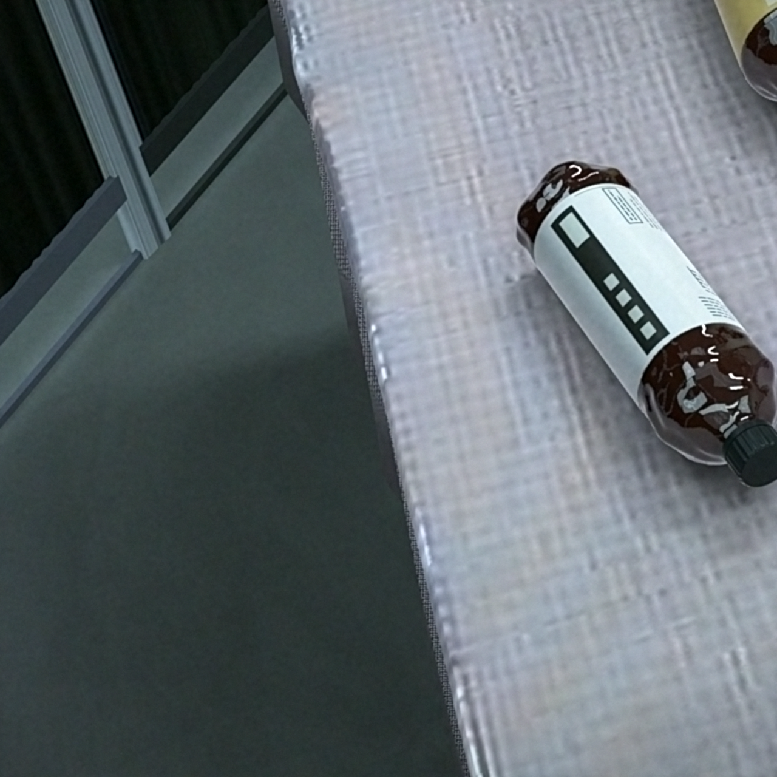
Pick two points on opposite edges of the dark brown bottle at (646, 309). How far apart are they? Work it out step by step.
Actual span ≈ 5.6 cm
Opposite edges: (596, 349), (697, 271)
Span in pixels = √((697 - 596)² + (349 - 271)²) = 128 px
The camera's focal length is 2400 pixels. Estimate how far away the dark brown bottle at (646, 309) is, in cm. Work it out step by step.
Depth = focal length · actual span / span in pixels = 2400 · 5.6 / 128 = 105.0 cm
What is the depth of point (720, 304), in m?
1.041
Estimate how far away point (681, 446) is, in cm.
101.5
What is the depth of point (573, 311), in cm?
108.1
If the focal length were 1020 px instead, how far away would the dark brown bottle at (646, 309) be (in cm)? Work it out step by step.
Depth = focal length · actual span / span in pixels = 1020 · 5.6 / 128 = 44.6 cm
